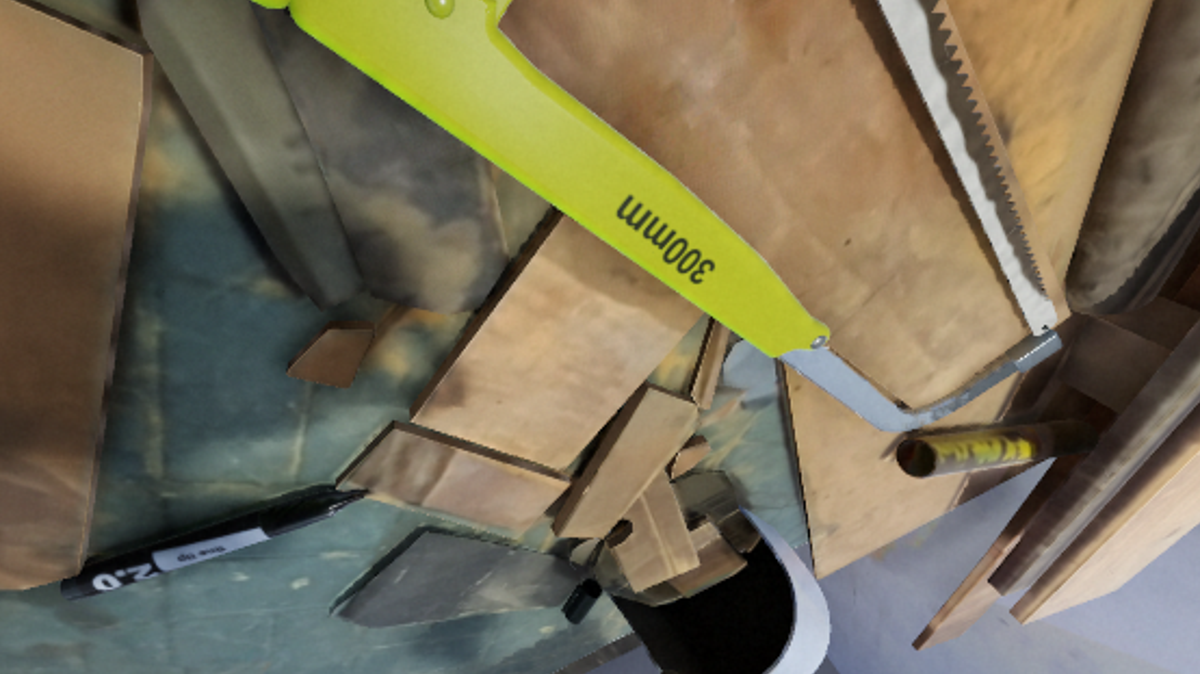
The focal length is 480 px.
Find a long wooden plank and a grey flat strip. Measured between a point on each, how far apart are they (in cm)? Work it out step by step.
Long wooden plank: at (1146, 421), depth ≈ 25.8 cm
Grey flat strip: at (178, 11), depth ≈ 10.2 cm
Gap across the image ≈ 41.3 cm
Depth gap = 25.8 - 10.2 = 15.6 cm
Total distance = √(gap across the image² + depth gap²) = √(41.3² + 15.6²) = 44.1 cm
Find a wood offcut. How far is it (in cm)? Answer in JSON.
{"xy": [633, 432], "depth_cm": 22.5}
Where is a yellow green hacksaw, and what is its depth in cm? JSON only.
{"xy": [425, 37], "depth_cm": 10.1}
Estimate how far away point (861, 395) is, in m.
0.248
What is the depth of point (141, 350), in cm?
14.7
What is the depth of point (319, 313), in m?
0.156
